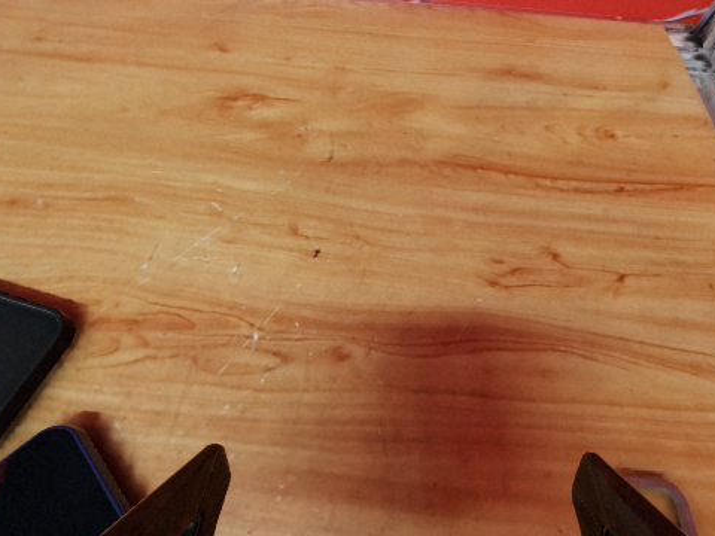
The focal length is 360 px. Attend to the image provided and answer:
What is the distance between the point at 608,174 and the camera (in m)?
0.237

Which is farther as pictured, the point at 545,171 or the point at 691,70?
the point at 691,70

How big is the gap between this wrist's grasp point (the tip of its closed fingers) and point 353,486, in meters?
0.083

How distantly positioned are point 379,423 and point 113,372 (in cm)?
13.5

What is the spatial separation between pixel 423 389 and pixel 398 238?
90mm

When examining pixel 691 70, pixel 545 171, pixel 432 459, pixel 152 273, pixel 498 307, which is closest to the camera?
pixel 432 459

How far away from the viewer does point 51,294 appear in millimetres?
215

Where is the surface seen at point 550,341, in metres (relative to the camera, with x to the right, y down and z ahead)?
(0.106, 0.040, 0.188)

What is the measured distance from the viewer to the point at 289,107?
0.909 ft

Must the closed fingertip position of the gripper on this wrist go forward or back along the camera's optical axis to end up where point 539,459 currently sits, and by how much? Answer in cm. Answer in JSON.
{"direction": "forward", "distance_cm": 6.9}

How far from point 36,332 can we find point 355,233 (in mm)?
173

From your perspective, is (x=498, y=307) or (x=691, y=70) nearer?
(x=498, y=307)

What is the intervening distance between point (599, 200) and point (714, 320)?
9.5 cm

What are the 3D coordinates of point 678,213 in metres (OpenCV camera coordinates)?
(0.214, -0.036, 0.221)

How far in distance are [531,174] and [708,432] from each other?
17.3 centimetres

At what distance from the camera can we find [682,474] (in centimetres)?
15.6

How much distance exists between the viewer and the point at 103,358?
0.197 m

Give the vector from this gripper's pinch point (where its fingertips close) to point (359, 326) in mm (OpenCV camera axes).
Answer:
(-8, -21, 103)

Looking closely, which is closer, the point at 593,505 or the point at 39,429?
the point at 593,505

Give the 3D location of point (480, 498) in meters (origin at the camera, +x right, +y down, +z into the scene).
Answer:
(0.056, 0.103, 0.158)

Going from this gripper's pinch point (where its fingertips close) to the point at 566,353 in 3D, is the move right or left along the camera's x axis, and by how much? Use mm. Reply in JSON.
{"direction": "right", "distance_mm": 102}

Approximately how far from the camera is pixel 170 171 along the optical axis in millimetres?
252

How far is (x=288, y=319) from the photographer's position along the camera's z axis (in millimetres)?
201

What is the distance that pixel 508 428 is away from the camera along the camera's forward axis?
170 mm

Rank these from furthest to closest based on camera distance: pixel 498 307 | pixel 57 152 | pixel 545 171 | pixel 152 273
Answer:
pixel 57 152 → pixel 545 171 → pixel 152 273 → pixel 498 307

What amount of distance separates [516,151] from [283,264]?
180 mm

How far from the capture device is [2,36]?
1.072 ft
